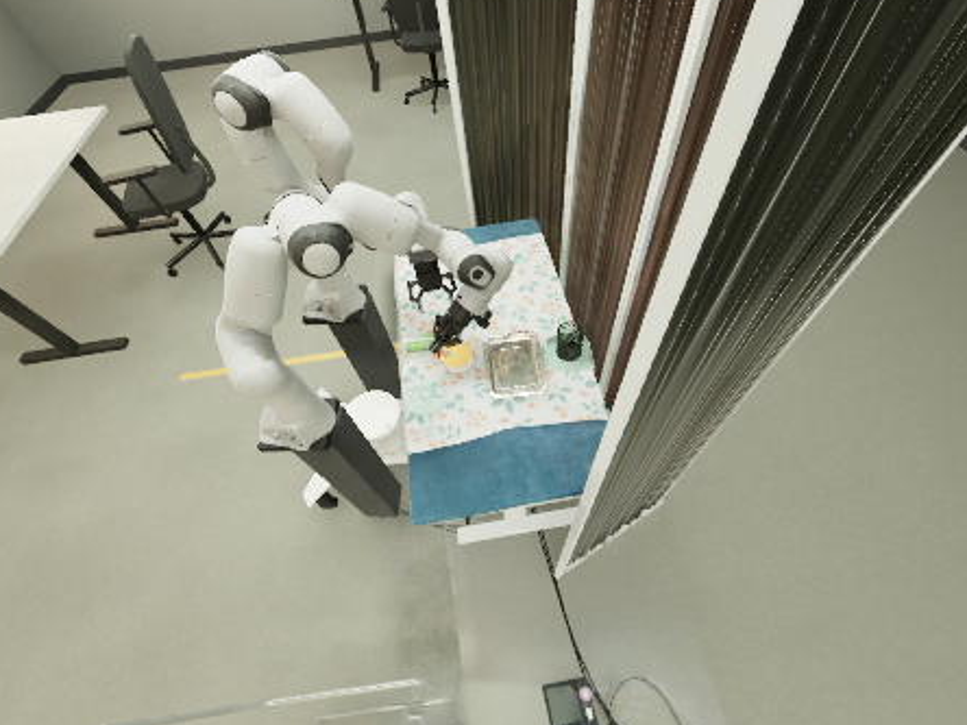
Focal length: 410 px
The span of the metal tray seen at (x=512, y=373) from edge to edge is 0.19 m.
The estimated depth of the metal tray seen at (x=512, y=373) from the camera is 1.32 m.
